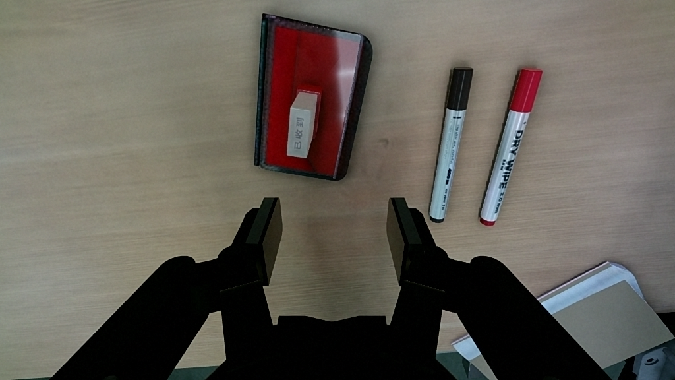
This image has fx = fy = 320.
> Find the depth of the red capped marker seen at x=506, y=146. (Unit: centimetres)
Maybe 28.0 centimetres.
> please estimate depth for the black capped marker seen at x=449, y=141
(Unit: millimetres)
The black capped marker seen at x=449, y=141 sits about 276 millimetres away.
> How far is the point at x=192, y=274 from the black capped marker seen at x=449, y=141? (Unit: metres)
Around 0.234 metres, point to point.
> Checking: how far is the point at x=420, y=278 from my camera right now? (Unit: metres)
0.103 metres, roughly.
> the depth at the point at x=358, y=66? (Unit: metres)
0.253 metres from the camera.
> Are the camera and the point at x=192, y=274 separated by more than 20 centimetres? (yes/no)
no
